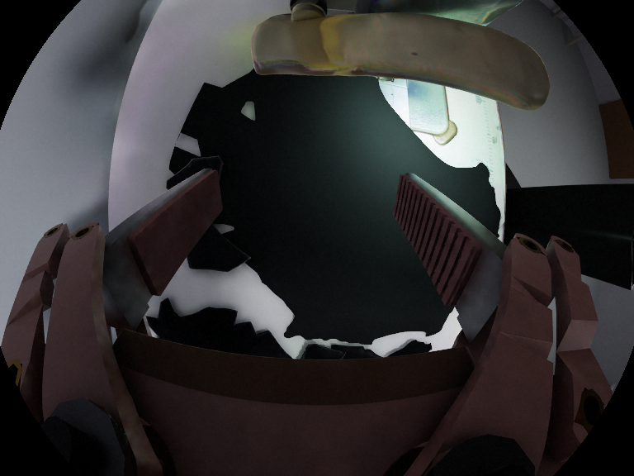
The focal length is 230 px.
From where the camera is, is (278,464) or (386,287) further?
(386,287)

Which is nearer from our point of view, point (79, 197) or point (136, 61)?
point (136, 61)

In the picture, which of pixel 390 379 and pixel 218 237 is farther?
pixel 218 237

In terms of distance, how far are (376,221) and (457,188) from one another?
0.354 feet

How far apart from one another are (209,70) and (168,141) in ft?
0.33

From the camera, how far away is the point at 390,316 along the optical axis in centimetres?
23.6

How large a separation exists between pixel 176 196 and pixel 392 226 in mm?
198

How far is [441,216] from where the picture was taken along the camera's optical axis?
59 millimetres

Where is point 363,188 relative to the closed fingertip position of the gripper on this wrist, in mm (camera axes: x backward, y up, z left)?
(-110, 21, -49)

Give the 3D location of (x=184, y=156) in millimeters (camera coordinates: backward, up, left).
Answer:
(-220, 92, 149)

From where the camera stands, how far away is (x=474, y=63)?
0.223 ft

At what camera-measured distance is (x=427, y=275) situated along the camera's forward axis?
0.23 m

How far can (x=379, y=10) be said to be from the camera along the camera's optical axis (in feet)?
0.28

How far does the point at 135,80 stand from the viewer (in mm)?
206

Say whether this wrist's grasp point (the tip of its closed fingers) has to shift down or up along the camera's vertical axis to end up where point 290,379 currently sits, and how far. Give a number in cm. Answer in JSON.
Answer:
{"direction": "down", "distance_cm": 4.0}

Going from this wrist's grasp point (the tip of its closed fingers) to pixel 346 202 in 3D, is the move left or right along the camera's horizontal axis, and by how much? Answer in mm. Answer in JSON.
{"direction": "right", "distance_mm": 32}

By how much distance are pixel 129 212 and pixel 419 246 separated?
322mm

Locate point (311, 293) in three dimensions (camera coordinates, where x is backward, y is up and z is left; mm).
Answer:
(-233, -57, 6)

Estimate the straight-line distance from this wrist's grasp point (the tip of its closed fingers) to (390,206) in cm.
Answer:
13.6

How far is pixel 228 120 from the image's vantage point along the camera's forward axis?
0.21 meters

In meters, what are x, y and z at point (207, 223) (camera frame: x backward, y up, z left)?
(-0.084, 0.006, 0.043)

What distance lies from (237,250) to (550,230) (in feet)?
1.77

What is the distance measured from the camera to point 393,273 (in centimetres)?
22.7

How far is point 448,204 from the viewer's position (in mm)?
62

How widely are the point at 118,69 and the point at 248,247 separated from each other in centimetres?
70.7

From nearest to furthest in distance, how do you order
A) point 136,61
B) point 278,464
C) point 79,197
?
point 278,464, point 136,61, point 79,197

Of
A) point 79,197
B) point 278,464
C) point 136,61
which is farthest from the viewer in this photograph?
point 79,197
